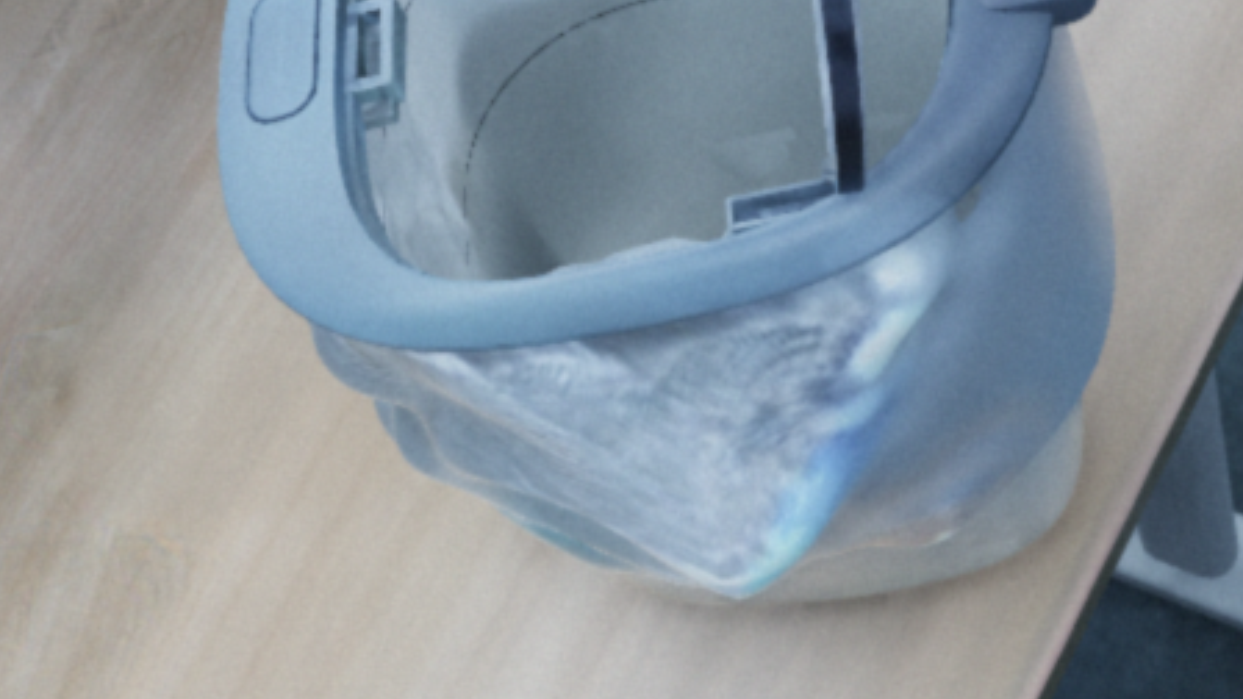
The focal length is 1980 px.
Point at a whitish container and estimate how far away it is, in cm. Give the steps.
Position in the image: (994, 317)
Opposite edges: (469, 493), (1114, 237)
Size in pixels = √((1114 − 469)² + (493 − 237)²) = 694 px
Real size ≈ 18.8 cm
Distance from the camera = focal length × real size / size in pixels = 1980 × 18.8 / 694 = 53.6 cm
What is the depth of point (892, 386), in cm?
47.5
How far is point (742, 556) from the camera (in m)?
0.48
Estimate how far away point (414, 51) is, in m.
0.60
